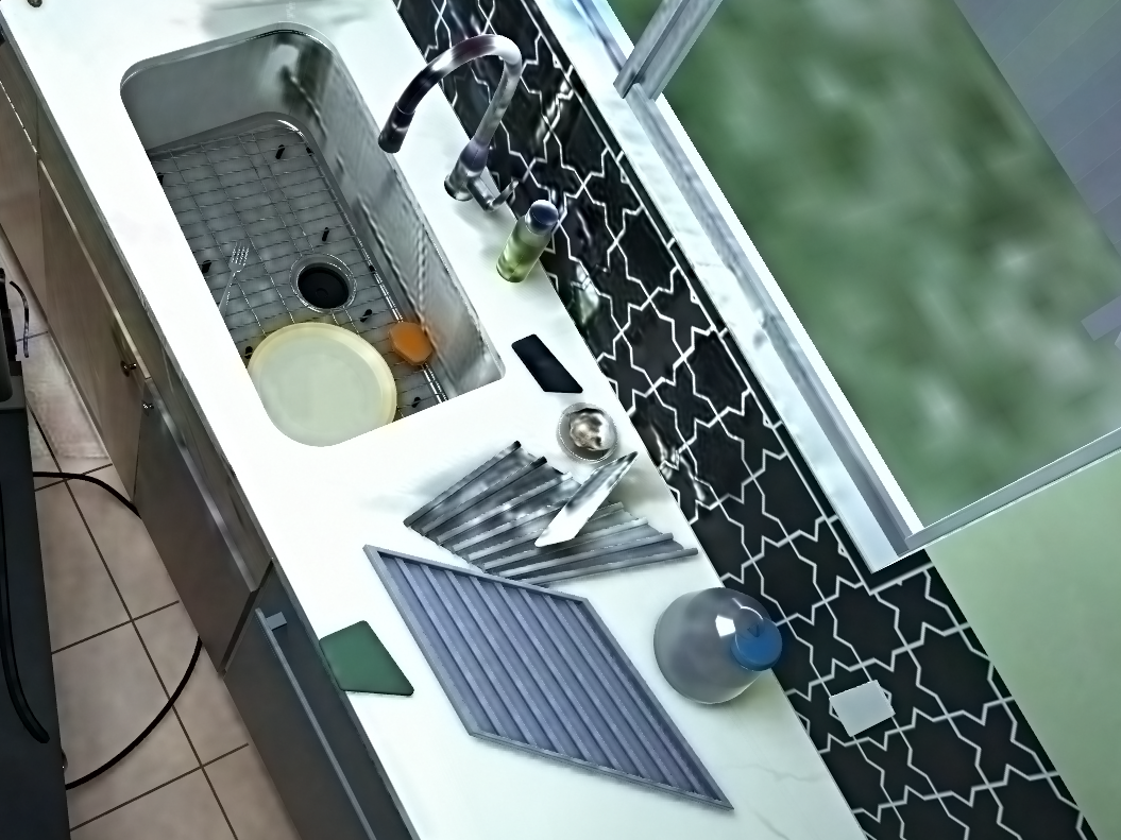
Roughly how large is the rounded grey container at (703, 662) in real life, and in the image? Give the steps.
Actual size ≈ 19.3 cm
Opposite edges: (667, 681), (759, 602)
Apparent size = sqrt((759 - 667)^2 + (681 - 602)^2) = 121 px
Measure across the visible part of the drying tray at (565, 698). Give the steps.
Actual size ≈ 25.8 cm
Opposite edges: (526, 751), (572, 594)
Apparent size = sqrt((572 - 526)^2 + (751 - 594)^2) = 164 px
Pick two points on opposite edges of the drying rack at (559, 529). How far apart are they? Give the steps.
Actual size ≈ 21.1 cm
Opposite edges: (535, 456), (558, 580)
Apparent size = sqrt((558 - 535)^2 + (580 - 456)^2) = 126 px
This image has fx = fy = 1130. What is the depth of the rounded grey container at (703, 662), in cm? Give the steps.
Depth = focal length * actual size / apparent size = 1130 * 19.3 / 121 = 180.2 cm
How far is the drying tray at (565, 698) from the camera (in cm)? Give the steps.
Depth = focal length * actual size / apparent size = 1130 * 25.8 / 164 = 177.8 cm
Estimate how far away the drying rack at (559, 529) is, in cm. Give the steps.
Depth = focal length * actual size / apparent size = 1130 * 21.1 / 126 = 189.2 cm
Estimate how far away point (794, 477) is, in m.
1.65
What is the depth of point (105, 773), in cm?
230.5
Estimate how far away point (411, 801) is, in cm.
159.0
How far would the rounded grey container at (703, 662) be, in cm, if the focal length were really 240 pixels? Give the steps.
Depth = focal length * actual size / apparent size = 240 * 19.3 / 121 = 38.3 cm
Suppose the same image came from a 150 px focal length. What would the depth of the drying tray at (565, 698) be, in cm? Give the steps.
Depth = focal length * actual size / apparent size = 150 * 25.8 / 164 = 23.6 cm
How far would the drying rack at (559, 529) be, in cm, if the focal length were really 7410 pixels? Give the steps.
Depth = focal length * actual size / apparent size = 7410 * 21.1 / 126 = 1240.9 cm
